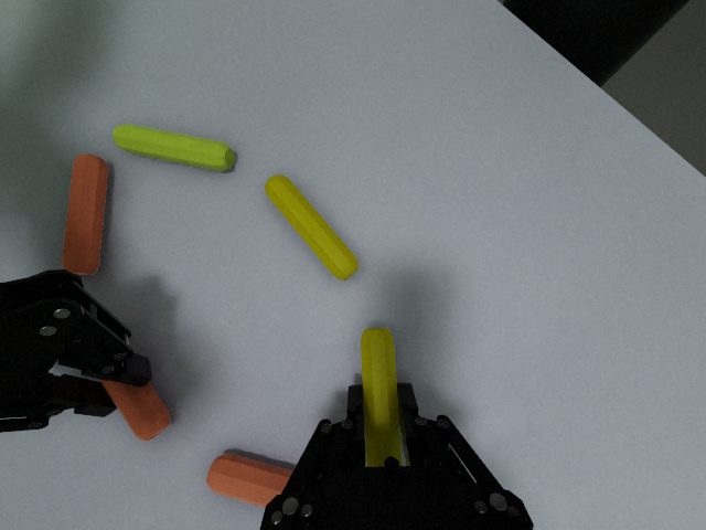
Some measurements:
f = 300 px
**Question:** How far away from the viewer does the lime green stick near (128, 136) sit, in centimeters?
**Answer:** 20.9

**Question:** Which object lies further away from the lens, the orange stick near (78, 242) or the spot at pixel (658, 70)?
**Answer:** spot at pixel (658, 70)

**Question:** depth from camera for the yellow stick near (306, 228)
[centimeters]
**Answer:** 19.2

